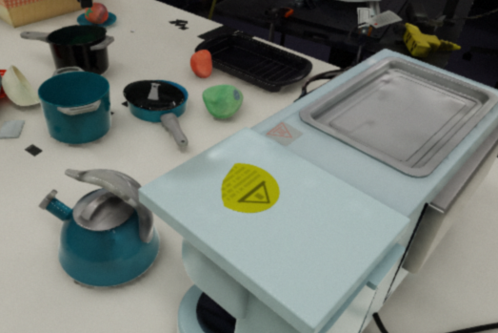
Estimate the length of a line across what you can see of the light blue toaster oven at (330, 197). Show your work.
Real span ≈ 22.7 cm
Edge pixels: (276, 113), (392, 292)
Span in pixels = √((392 − 276)² + (292 − 113)²) = 213 px
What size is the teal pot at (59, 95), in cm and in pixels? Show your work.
Real span ≈ 10.7 cm
Edge pixels: (41, 106), (110, 103)
Span in pixels = √((110 − 41)² + (106 − 103)²) = 69 px
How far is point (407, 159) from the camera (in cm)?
47.5
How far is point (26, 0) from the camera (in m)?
1.116
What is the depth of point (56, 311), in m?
0.534
